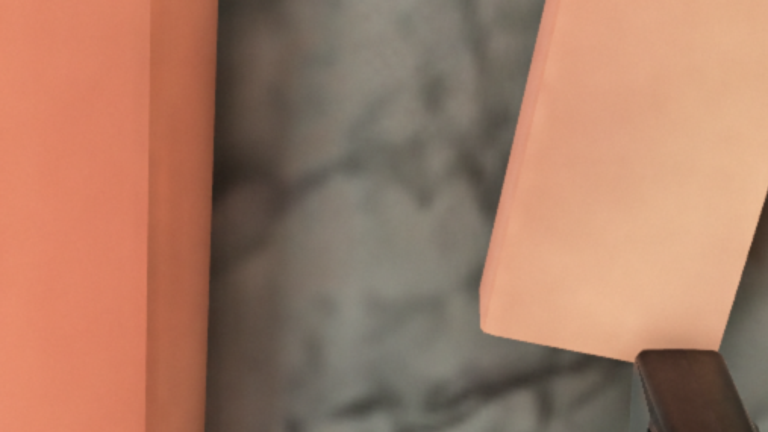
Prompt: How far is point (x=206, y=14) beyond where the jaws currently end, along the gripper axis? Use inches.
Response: 0.3 inches

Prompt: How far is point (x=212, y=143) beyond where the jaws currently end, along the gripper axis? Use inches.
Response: 0.6 inches

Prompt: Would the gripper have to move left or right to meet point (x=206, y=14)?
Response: Left

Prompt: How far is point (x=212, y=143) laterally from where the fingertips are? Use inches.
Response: Left 2.8 inches

